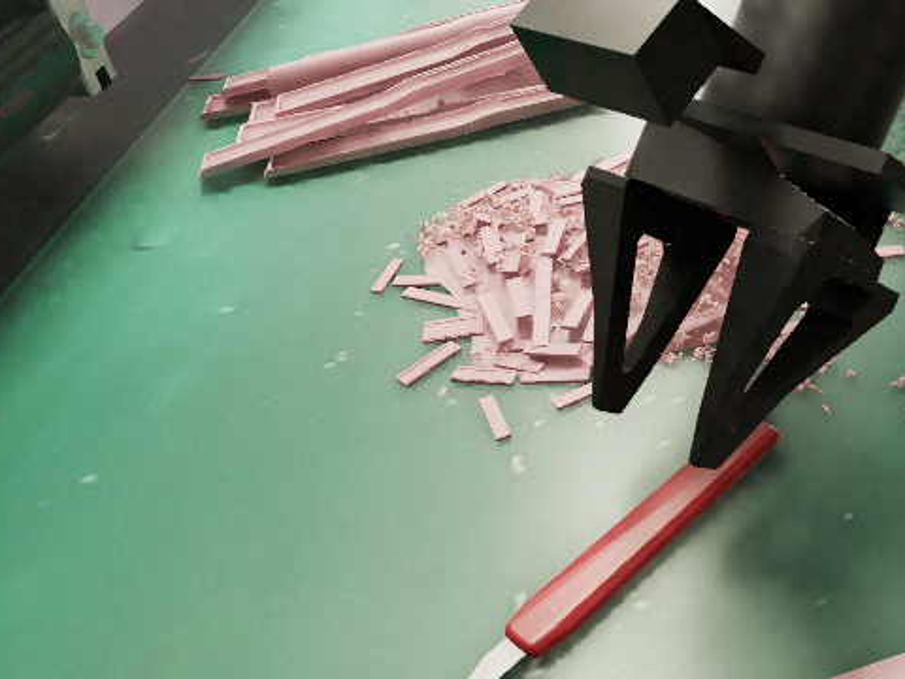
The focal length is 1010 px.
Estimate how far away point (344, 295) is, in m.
0.484
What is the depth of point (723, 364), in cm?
29.5
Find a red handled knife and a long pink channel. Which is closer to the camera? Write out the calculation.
Red handled knife: at (658, 513), depth ≈ 33.2 cm
Long pink channel: at (462, 74), depth ≈ 59.6 cm
Depths: 33.2 < 59.6
Answer: red handled knife
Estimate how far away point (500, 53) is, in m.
0.621
